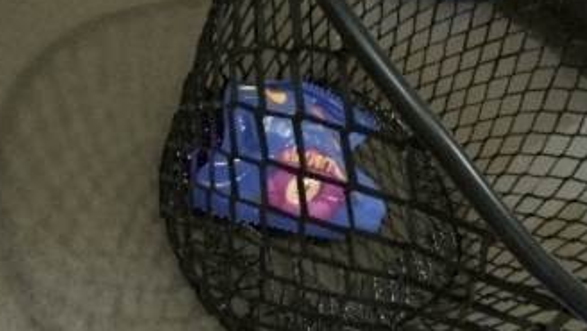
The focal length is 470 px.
**Question:** Given the black basket seen at <578, 301> and the spot at pixel <433, 272>, return the one farther from the camera.
**Answer:** the spot at pixel <433, 272>

**Question:** Which is further off, the spot at pixel <278, 101> or the spot at pixel <129, 288>?
**Answer:** the spot at pixel <278, 101>

**Question:** Nearer to camera: the spot at pixel <6, 113>, or the spot at pixel <485, 50>?
**Answer:** the spot at pixel <6, 113>

